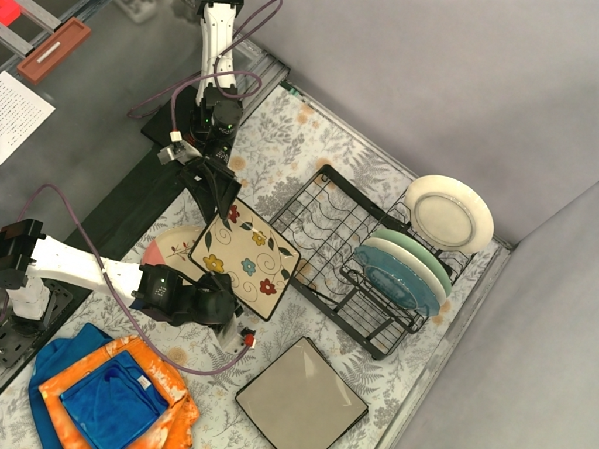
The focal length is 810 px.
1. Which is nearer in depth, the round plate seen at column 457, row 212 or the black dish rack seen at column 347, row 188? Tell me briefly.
The round plate, I think.
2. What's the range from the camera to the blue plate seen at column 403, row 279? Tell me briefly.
155 centimeters.
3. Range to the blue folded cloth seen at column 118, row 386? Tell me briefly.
The depth is 162 centimeters.
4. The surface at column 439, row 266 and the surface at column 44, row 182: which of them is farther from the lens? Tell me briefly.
Probably the surface at column 44, row 182.
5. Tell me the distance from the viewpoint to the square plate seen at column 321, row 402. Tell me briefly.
177 centimeters or so.
